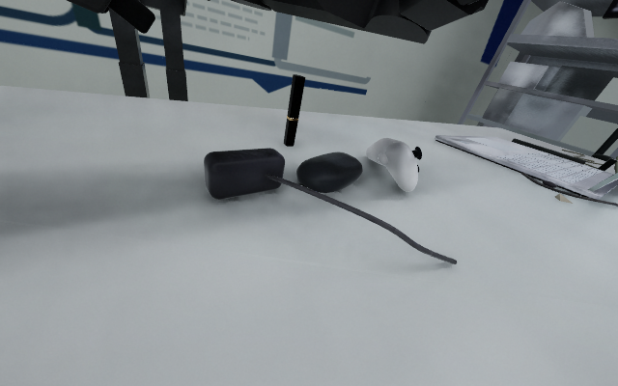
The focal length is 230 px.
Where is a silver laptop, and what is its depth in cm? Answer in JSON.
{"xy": [507, 154], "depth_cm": 55.3}
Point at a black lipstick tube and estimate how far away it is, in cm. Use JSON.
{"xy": [295, 94], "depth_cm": 30.6}
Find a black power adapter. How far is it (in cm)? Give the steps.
Location: (249, 167)
Edge pixels: (204, 176), (283, 171)
Span in the image = √((283 - 204)² + (176 - 171)²) = 79 px
Physical span ≈ 7.0 cm
Depth = focal length × physical span / span in the image = 230 × 7.0 / 79 = 20.4 cm
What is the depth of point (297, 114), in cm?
32.3
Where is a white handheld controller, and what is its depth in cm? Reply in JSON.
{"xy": [393, 154], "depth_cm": 27.4}
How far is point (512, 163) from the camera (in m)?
0.485
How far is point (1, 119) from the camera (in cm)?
24.8
